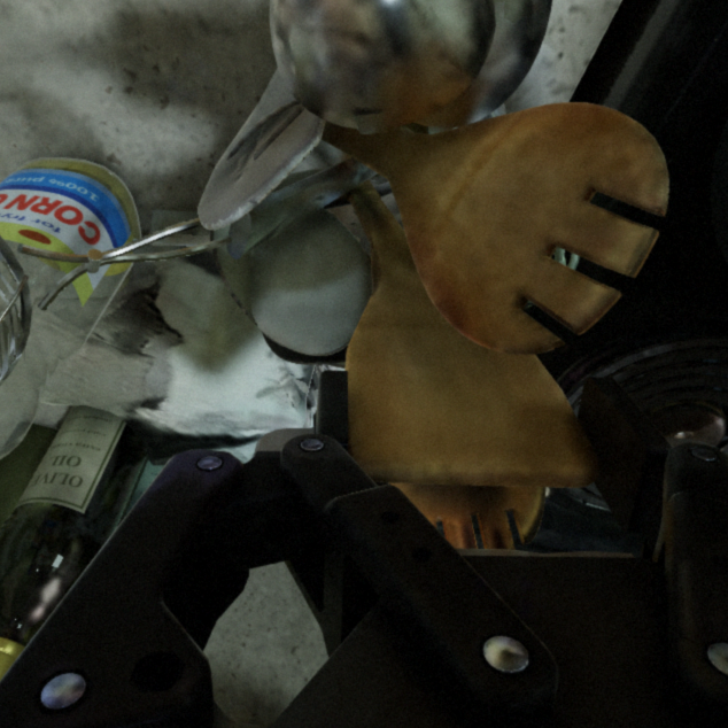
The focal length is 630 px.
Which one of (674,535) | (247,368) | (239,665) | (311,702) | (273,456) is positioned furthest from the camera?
(239,665)

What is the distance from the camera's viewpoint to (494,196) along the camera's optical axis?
0.510 ft

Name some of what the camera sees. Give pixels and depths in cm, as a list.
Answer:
- wooden slotted spoon (483,206): 15.8 cm

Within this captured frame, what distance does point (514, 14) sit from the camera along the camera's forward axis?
6.87 inches

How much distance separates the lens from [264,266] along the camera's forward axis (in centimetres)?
27.2

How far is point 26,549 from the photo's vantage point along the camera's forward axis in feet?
1.362

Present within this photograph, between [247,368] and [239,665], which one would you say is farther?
[239,665]

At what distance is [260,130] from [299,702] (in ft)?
0.620

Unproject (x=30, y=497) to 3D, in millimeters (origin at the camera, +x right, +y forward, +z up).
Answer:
(-241, 448, -97)

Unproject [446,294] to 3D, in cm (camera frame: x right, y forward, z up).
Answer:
(2.1, 16.4, 1.8)

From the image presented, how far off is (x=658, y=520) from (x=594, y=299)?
0.046 metres

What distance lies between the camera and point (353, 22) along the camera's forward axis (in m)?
0.146

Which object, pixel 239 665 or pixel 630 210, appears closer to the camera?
pixel 630 210

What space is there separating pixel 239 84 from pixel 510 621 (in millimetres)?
370

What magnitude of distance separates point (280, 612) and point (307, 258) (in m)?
0.441

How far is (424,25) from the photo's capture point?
0.148 metres

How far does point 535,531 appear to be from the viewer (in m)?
0.226

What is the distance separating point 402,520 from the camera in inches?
3.62
